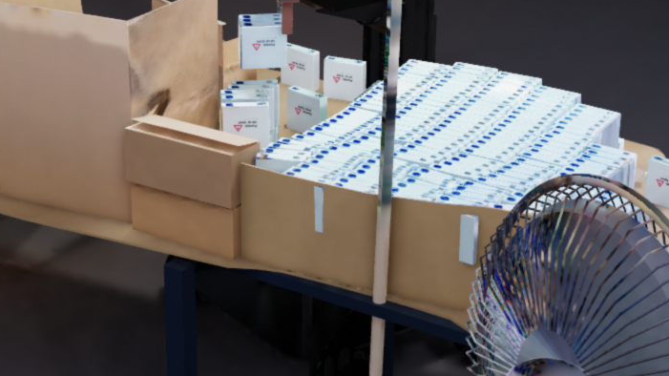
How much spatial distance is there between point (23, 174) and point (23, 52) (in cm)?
23.8

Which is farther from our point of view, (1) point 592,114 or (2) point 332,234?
(1) point 592,114

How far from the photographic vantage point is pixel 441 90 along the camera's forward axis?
3289 millimetres

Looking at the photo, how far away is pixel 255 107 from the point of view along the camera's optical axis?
10.532 ft

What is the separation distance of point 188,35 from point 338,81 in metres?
0.564

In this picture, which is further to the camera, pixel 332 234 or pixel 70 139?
pixel 70 139

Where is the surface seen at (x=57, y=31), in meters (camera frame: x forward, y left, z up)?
(3.067, 0.475, 0.268)

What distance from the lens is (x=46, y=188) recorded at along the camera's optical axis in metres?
3.212

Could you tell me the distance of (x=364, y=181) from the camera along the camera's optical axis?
2.933 meters

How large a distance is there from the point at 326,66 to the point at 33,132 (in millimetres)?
725

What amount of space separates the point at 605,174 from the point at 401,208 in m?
0.366

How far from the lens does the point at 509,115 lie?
3188mm

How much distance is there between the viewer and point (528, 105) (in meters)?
3.234

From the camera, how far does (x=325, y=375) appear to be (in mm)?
3952

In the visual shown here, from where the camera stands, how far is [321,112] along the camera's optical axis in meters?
3.478

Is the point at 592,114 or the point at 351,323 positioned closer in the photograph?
the point at 592,114

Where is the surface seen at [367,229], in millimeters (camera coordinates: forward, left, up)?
(2905, -54, -67)
